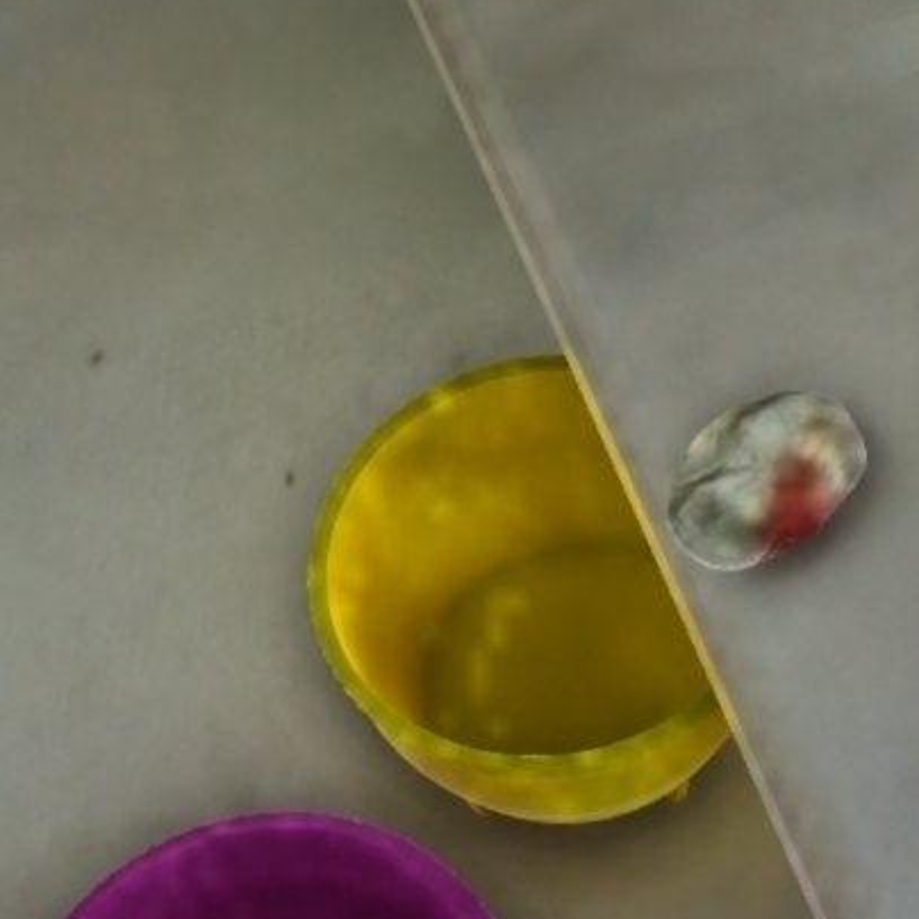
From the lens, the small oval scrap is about 0.264 m away.
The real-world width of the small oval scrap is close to 0.023 m.
